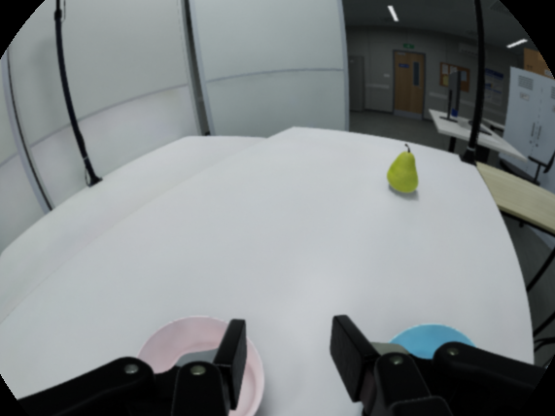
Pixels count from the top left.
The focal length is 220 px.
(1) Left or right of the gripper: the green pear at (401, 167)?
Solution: right
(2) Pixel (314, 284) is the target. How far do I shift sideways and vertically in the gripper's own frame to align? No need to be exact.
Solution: 4 centimeters right, 2 centimeters down
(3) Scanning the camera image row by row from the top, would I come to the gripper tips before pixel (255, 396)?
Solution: yes
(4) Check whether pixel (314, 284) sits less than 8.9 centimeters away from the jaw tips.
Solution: no
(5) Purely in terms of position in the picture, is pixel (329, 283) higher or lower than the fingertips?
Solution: higher
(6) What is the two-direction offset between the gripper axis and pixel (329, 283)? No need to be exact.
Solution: 6 centimeters right, 2 centimeters down
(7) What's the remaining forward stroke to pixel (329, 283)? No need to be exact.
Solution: 16 centimeters
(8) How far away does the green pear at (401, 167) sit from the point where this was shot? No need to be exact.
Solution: 37 centimeters
